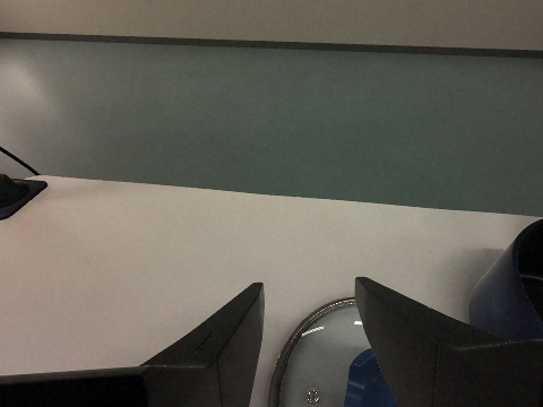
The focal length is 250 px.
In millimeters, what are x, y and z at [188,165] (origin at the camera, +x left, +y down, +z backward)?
(523, -247, -1726)

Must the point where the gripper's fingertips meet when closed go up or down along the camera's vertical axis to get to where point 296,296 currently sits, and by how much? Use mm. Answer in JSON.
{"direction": "down", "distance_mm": 58}

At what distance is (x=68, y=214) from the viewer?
37.2cm

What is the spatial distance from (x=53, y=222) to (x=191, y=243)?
0.191 m

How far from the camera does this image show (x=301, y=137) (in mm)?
1887

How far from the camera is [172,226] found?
34.0 cm

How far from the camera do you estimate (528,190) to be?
4.339ft

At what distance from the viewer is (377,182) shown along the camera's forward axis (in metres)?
1.472

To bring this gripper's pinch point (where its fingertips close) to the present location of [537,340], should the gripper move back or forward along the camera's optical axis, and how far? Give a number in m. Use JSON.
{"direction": "back", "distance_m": 0.074}

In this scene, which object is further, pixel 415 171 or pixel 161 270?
pixel 415 171

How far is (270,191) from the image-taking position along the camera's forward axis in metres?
1.488

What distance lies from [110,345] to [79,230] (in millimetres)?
169

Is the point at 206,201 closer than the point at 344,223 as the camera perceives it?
No

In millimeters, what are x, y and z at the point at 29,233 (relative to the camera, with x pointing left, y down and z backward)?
(295, 37, -352)

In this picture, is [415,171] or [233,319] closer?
[233,319]

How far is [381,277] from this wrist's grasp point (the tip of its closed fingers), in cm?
19.2

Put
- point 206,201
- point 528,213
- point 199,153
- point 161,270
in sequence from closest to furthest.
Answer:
point 161,270 → point 206,201 → point 528,213 → point 199,153

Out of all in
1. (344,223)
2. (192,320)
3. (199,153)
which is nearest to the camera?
(192,320)

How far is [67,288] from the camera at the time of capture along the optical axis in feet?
0.955

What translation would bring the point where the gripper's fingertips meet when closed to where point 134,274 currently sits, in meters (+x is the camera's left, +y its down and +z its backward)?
(0.163, 0.040, -0.190)

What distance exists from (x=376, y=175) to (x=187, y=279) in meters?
1.462

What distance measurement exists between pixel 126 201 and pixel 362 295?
0.373m

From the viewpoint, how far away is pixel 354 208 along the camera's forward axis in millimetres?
335

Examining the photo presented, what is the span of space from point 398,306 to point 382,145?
1.897 metres

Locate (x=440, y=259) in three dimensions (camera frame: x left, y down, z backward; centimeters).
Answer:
(-19.3, 6.4, -26.9)

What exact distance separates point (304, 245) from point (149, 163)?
67.51 inches

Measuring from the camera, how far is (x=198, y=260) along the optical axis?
30.0 centimetres
